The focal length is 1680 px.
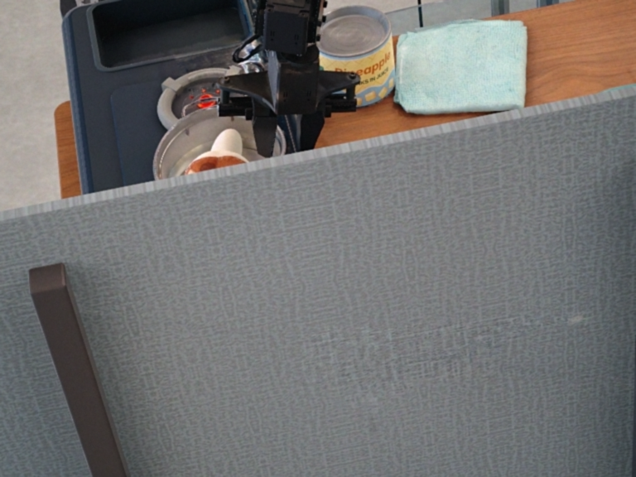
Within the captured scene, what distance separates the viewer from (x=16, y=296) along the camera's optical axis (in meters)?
1.00

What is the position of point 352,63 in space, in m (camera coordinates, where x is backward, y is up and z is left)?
(-1.348, 0.140, -0.028)

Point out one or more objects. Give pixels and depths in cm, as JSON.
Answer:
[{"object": "light teal folded cloth", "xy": [472, 55], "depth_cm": 140.2}]

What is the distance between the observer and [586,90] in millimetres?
1366

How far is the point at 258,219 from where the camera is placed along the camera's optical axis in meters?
0.99

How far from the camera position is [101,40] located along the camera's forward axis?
4.809 feet

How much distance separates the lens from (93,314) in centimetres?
102.4

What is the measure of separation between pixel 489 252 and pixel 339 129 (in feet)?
1.14

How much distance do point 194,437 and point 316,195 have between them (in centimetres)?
22.1

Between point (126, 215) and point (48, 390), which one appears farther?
point (48, 390)

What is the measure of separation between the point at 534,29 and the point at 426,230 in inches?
18.05

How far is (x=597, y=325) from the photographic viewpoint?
1108mm

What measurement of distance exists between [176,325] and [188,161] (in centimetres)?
25.2

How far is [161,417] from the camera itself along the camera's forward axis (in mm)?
1099

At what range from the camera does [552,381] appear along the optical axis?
1140 mm

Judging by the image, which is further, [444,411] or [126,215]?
[444,411]

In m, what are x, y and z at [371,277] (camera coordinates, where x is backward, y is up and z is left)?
(-1.042, -0.024, -0.033)

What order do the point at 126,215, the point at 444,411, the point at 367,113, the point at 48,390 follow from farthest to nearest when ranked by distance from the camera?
1. the point at 367,113
2. the point at 444,411
3. the point at 48,390
4. the point at 126,215
